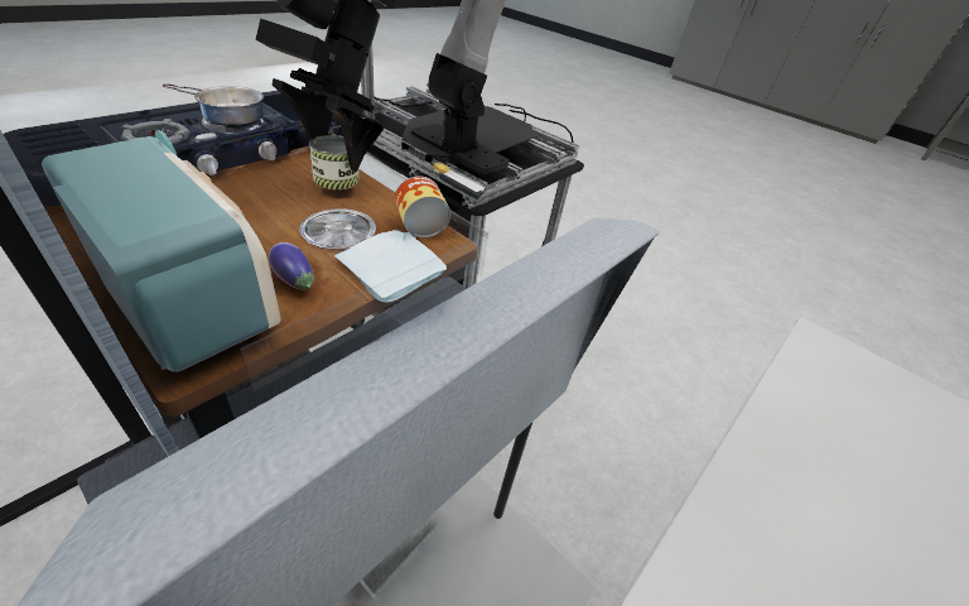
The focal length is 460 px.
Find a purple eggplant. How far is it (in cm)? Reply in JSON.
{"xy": [293, 261], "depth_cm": 52.0}
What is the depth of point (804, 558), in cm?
34.1
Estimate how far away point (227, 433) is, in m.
0.313
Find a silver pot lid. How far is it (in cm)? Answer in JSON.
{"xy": [348, 225], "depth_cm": 64.4}
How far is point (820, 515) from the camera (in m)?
0.369
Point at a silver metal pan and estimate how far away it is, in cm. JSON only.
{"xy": [244, 109], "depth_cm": 72.2}
